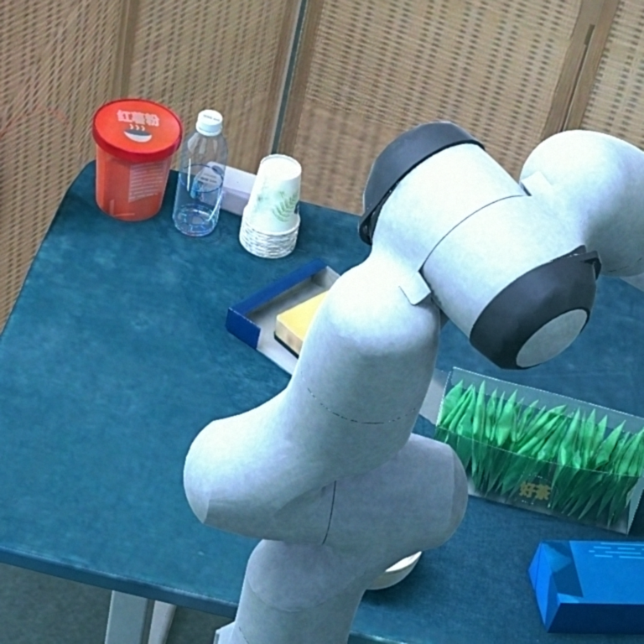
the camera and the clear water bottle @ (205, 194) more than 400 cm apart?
no

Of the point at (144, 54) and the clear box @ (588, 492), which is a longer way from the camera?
the point at (144, 54)

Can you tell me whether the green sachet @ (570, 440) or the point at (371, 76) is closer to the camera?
the green sachet @ (570, 440)

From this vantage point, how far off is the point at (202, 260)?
260 cm

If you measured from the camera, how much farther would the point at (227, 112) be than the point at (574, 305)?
173 cm

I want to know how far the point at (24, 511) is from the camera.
224 cm

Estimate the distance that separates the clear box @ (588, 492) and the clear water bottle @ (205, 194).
63 cm

